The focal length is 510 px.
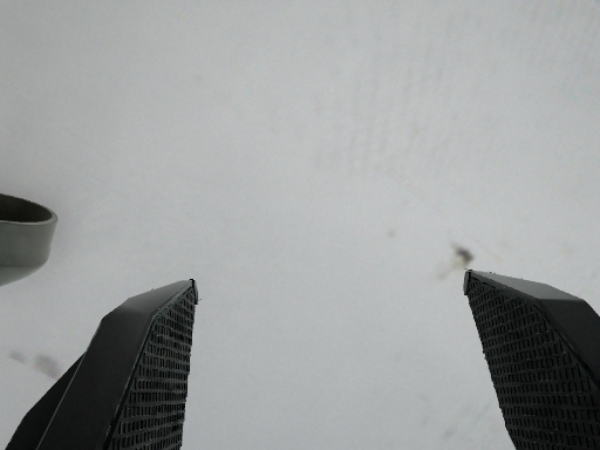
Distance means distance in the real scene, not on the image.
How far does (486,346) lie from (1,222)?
12.2 cm

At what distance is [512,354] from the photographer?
0.084 metres

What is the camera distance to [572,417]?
0.217ft

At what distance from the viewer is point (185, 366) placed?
3.62 inches

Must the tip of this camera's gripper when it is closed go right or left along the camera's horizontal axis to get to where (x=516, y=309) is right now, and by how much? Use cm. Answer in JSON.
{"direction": "right", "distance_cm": 3.0}

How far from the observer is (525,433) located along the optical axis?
0.080 meters

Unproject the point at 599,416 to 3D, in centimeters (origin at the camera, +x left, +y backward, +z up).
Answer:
(-3.6, -6.0, -2.3)

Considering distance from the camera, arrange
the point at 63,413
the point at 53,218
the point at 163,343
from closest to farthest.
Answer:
the point at 63,413 < the point at 163,343 < the point at 53,218

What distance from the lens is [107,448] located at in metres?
0.054

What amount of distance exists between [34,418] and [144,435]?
1.4cm

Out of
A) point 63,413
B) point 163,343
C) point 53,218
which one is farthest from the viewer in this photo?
point 53,218

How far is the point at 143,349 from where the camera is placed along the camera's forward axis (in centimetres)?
6.8

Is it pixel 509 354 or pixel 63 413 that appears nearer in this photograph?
pixel 63 413

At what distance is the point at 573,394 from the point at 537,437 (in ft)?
0.049

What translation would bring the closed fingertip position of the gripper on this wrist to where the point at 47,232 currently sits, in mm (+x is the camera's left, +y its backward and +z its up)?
(77, -38, 10)

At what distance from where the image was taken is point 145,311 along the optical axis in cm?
7.6

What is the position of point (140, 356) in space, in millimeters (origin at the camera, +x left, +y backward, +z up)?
(21, -67, -17)

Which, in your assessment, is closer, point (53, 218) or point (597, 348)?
point (597, 348)

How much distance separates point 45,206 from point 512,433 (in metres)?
0.143

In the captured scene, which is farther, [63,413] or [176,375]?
[176,375]

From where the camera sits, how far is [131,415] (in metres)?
0.062

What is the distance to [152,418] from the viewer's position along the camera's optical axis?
0.070 m

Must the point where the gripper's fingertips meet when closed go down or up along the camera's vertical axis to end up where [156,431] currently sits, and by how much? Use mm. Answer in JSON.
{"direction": "down", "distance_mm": 17}

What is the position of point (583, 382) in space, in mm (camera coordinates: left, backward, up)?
(-35, -63, -20)

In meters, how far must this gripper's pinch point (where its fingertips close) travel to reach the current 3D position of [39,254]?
0.088

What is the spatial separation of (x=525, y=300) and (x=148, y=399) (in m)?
0.058

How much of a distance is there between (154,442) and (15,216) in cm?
11.7
